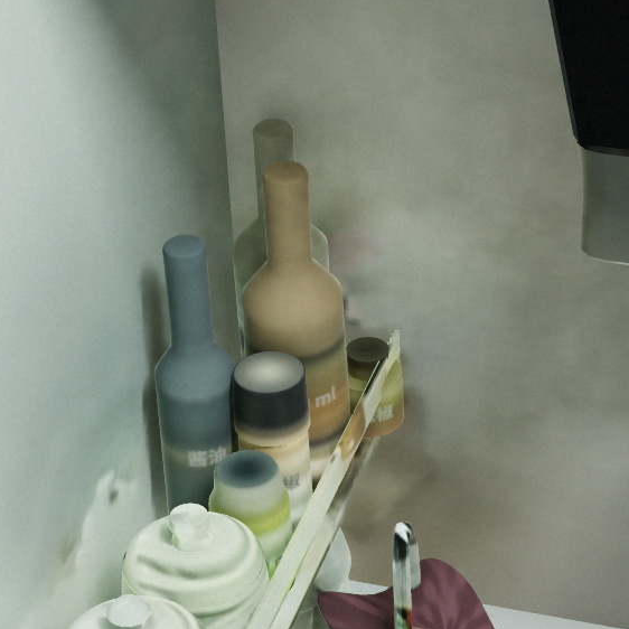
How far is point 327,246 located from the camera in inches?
56.36

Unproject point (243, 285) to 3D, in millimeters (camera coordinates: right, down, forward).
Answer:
(-46, -19, 1430)

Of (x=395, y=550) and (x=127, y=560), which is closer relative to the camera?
(x=127, y=560)

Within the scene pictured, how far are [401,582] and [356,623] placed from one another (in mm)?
63

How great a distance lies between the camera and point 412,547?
1.408 m

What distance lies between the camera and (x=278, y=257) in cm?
134.1

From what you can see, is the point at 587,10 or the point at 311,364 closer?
the point at 587,10

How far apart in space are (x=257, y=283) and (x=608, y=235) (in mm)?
230

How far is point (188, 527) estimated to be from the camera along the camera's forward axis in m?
1.254

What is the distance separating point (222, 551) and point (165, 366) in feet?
0.428

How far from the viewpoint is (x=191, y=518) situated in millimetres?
1258

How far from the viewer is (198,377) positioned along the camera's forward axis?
1.325 meters

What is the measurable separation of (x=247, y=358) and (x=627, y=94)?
320 millimetres

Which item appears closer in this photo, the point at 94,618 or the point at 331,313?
the point at 94,618

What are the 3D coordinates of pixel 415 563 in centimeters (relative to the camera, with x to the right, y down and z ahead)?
(6.5, 16.1, 141.9)

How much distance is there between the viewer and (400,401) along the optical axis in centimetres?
147.6

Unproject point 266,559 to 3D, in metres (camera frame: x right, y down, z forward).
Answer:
(-0.029, 0.148, 1.327)

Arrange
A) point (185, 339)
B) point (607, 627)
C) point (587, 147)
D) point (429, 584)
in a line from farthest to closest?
1. point (607, 627)
2. point (429, 584)
3. point (185, 339)
4. point (587, 147)

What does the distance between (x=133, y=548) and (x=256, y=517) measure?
79 millimetres

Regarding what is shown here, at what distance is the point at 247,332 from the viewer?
1.370 meters

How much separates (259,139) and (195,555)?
10.89 inches

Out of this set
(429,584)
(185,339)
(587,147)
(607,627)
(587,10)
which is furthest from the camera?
(607,627)

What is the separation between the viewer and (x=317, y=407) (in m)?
1.384
